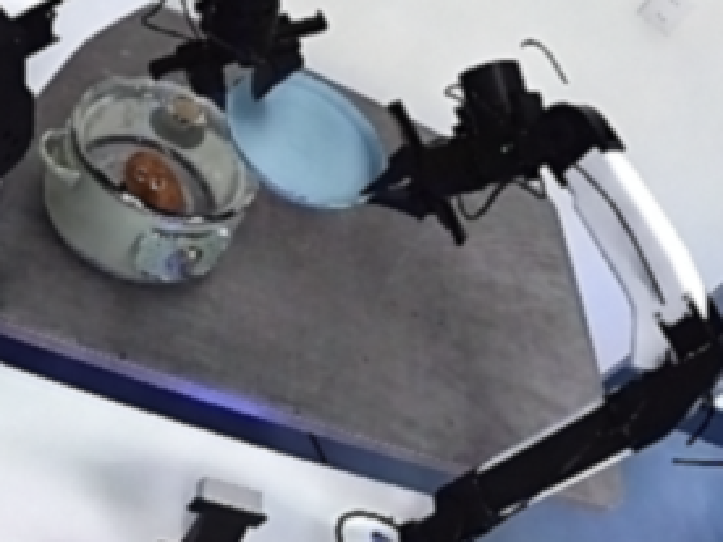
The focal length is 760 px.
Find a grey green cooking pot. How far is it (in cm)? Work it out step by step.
Position in the image: (72, 210)
Endpoints: (39, 158), (215, 261)
Span in pixels = √((215 - 39)² + (261 - 158)²) = 204 px
True span ≈ 23.7 cm
Depth = focal length · true span / span in pixels = 760 · 23.7 / 204 = 88.3 cm
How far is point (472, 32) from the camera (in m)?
1.325
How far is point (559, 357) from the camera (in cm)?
127.1
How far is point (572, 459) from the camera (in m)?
0.679
